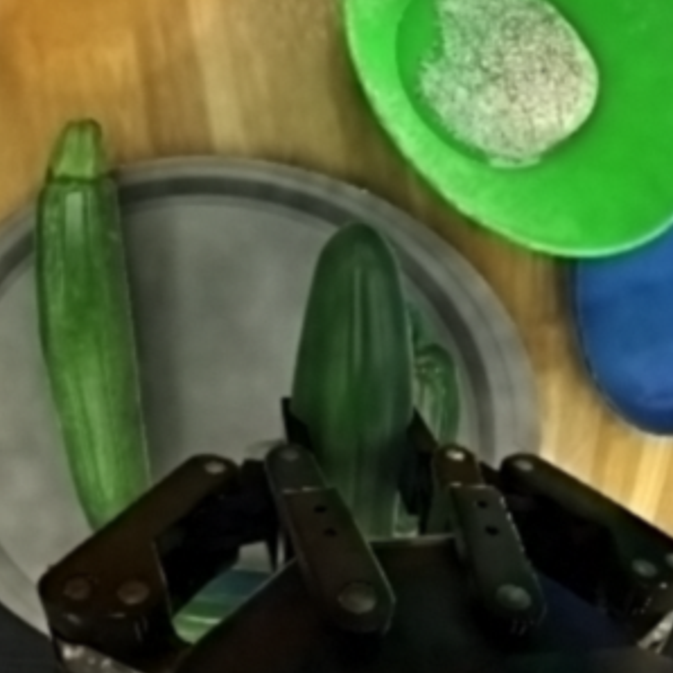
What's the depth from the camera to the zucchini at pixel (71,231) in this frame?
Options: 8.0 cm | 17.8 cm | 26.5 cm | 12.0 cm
17.8 cm

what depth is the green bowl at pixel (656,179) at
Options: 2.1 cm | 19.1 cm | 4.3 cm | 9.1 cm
19.1 cm

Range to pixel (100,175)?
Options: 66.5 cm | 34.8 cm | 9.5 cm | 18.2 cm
18.2 cm

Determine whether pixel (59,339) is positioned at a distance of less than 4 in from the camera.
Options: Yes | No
No

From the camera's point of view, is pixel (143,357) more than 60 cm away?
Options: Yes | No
No

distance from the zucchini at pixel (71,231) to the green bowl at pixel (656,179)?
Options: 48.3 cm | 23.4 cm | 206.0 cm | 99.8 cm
23.4 cm

